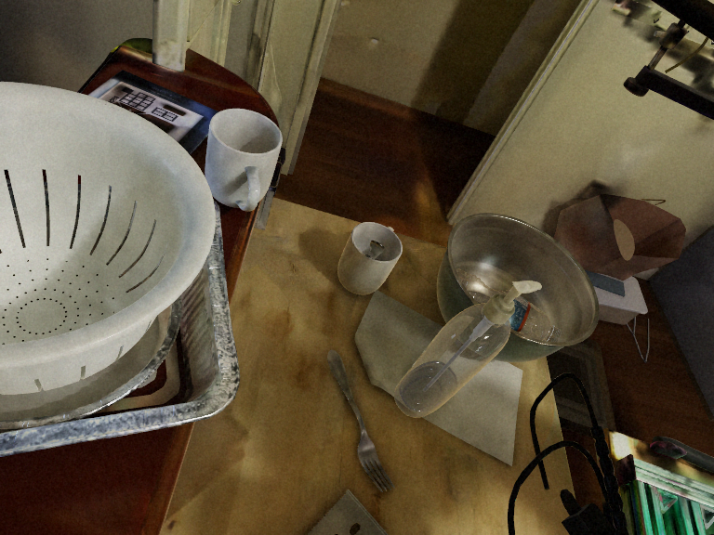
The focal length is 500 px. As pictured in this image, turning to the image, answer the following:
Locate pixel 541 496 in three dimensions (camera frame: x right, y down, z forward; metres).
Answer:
(0.254, 0.316, 0.691)

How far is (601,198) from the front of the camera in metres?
2.155

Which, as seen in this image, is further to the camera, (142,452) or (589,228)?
(589,228)

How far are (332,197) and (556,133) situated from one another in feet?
3.344

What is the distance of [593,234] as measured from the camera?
2161 millimetres

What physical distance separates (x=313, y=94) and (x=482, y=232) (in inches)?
55.82

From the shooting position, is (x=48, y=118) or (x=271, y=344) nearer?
(x=48, y=118)

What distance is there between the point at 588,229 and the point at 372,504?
6.275 ft

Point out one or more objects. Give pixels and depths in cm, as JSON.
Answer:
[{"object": "clear pump bottle", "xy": [413, 395], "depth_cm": 66.5}, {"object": "aluminium foil tray", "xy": [199, 332], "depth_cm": 47.1}, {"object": "fork", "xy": [365, 447], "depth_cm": 65.0}, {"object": "paper bag", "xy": [625, 247], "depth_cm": 194.3}, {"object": "white mug", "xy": [234, 140], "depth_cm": 62.8}, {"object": "white colander", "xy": [50, 323], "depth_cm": 45.1}]

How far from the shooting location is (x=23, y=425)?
0.361 metres

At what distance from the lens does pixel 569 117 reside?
6.760ft

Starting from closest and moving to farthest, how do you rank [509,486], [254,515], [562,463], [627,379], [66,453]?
[66,453] < [254,515] < [509,486] < [562,463] < [627,379]

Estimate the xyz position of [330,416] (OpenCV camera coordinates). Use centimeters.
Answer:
(-3.5, 19.9, 66.7)

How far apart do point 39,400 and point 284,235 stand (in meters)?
0.484

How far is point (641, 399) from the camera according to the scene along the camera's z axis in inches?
85.21

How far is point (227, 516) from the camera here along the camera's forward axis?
1.818 feet

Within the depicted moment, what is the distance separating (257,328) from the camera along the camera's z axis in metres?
0.717

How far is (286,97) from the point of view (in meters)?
2.074
